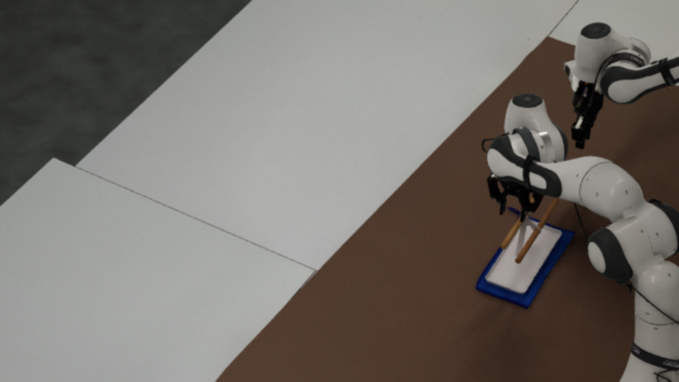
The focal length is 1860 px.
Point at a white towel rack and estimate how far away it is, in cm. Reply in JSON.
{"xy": [520, 246], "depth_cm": 455.0}
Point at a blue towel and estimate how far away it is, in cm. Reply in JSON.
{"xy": [567, 236], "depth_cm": 463.1}
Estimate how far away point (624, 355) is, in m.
4.344
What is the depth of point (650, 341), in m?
3.870
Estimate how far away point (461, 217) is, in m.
4.689
